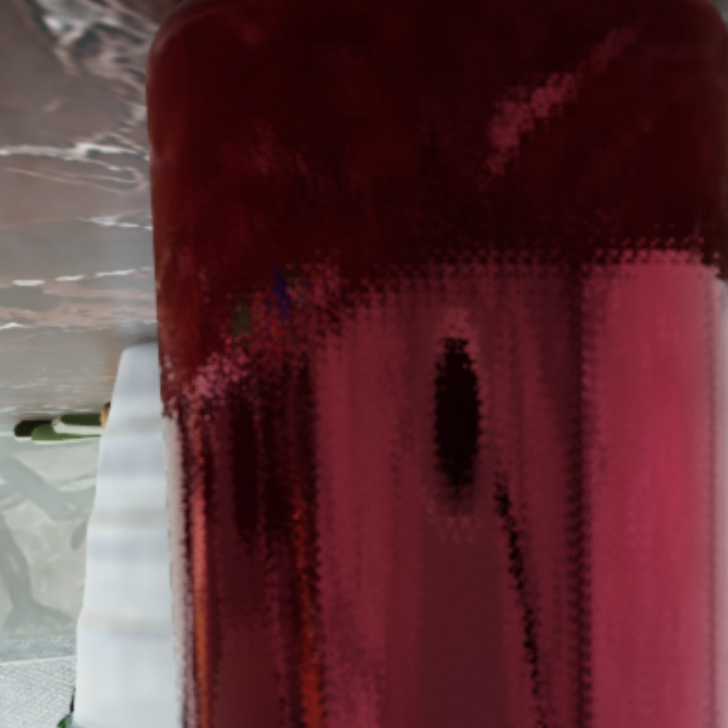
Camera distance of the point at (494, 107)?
About 6.0 cm from the camera.
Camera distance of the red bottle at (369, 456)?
About 6.1 cm from the camera.
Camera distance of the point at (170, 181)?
About 7.2 cm from the camera.
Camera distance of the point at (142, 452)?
About 26.9 cm from the camera.
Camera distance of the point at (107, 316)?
About 24.3 cm from the camera.
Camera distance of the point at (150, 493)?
About 26.5 cm from the camera.
